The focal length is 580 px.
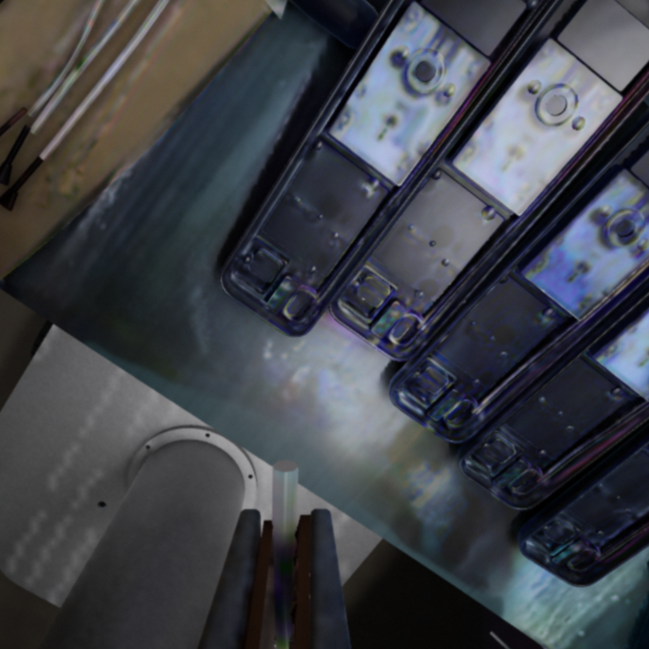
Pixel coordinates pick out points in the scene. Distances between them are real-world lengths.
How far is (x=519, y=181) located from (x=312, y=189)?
4.99 inches

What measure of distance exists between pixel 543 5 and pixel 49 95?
30.2 cm

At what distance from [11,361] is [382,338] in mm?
1047

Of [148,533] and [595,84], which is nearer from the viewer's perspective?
[595,84]

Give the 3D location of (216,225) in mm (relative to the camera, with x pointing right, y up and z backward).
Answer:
(-76, 70, -410)

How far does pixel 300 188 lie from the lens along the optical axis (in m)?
0.378

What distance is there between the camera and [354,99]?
34.1 cm

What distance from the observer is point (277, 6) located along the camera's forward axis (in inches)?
14.70

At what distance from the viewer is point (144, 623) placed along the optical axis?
49.2 centimetres

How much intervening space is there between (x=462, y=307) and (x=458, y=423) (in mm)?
98

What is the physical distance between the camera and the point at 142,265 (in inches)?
16.39

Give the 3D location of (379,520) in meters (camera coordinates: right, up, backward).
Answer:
(0.045, -0.159, -0.471)

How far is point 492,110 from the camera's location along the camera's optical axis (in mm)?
342

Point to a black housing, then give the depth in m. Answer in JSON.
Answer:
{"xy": [299, 221], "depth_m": 0.387}

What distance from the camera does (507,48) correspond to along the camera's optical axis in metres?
0.324

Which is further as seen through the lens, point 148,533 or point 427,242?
point 148,533

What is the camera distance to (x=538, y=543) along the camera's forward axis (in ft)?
1.512

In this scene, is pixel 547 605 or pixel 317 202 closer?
pixel 317 202
